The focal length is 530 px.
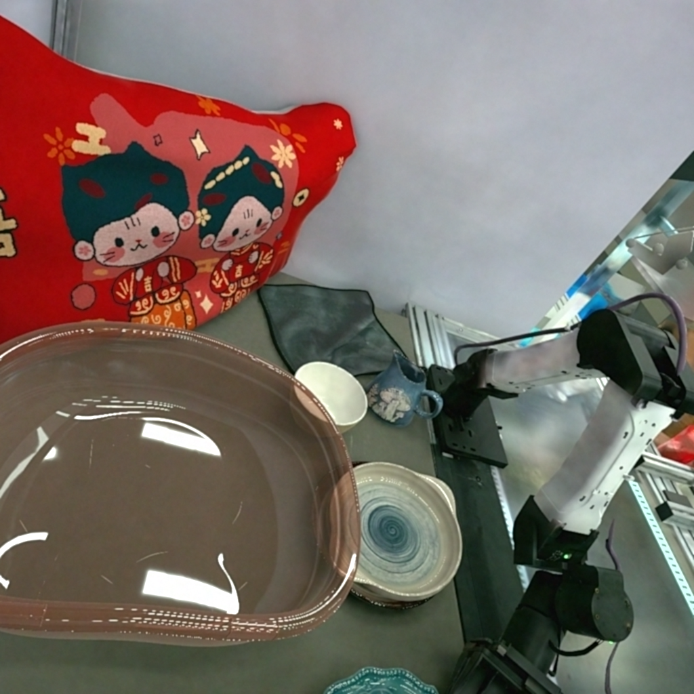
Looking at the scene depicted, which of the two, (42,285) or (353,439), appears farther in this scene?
(353,439)

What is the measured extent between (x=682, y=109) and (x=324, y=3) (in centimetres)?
63.6

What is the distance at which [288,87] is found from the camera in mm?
878

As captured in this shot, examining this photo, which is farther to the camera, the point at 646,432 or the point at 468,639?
the point at 468,639

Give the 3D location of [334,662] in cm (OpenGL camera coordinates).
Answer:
(-1.4, -34.5, -57.8)

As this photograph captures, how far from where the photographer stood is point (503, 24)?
824 millimetres

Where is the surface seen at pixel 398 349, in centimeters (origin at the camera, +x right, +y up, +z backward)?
(10.0, -0.5, -103.8)

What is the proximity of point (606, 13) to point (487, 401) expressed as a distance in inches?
26.18

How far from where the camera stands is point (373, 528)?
700mm

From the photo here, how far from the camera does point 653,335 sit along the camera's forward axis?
604 millimetres

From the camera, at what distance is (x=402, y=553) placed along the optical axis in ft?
2.26

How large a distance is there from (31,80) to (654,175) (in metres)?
1.01

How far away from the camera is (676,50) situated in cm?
85.6

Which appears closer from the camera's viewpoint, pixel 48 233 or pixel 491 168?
pixel 48 233

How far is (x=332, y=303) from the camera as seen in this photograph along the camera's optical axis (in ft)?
3.43

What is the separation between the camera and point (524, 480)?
0.93 metres

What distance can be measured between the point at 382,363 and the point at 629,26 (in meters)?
0.67
